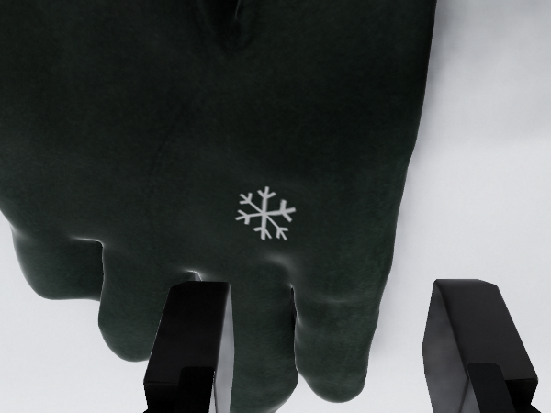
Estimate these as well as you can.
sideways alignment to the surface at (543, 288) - right by 5.2 cm
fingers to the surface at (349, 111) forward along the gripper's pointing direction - 2.4 cm
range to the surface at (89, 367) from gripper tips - 15.1 cm
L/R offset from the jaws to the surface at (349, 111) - right by 0.4 cm
